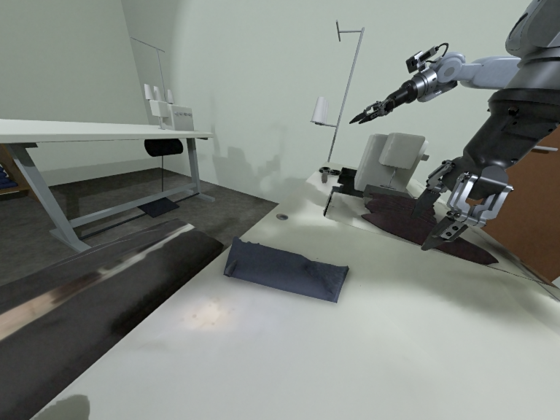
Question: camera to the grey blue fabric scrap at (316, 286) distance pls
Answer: 8.0 inches.

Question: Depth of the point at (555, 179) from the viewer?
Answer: 44.7 inches.

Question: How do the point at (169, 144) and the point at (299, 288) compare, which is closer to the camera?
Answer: The point at (299, 288).

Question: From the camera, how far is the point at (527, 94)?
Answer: 6.0 inches.

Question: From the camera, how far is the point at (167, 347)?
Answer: 5.4 inches.

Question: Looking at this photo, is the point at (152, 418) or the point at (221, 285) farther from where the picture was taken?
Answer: The point at (221, 285).

